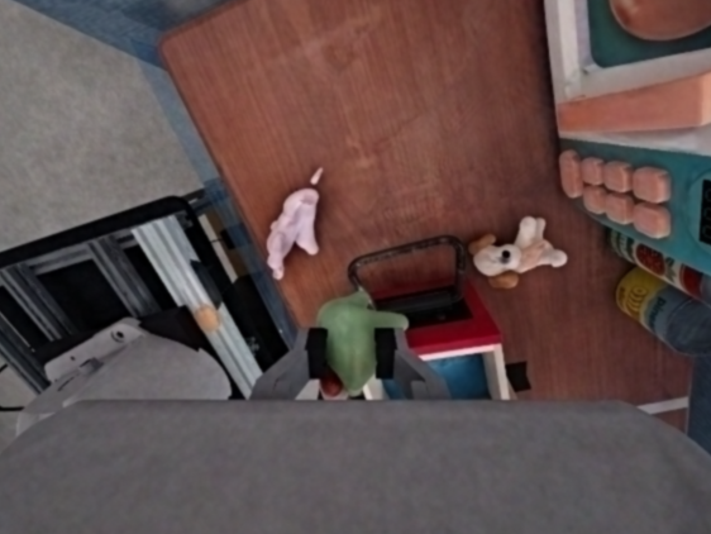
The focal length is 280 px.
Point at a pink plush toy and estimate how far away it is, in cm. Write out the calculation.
Pixel: (301, 229)
Opposite edges: (270, 234), (313, 234)
Span in the image = 313 - 270 = 43 px
Physical span ≈ 3.9 cm
Depth = focal length · physical span / span in the image = 280 · 3.9 / 43 = 25.4 cm
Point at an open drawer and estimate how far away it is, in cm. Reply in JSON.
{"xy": [456, 329], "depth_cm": 21.5}
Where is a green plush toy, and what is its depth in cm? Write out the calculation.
Pixel: (354, 341)
Opposite edges: (316, 322), (375, 365)
Span in the image = √((375 - 316)² + (365 - 322)²) = 73 px
Physical span ≈ 3.7 cm
Depth = focal length · physical span / span in the image = 280 · 3.7 / 73 = 14.2 cm
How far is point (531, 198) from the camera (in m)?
0.246
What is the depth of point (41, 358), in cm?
33.0
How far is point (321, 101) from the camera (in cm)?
23.2
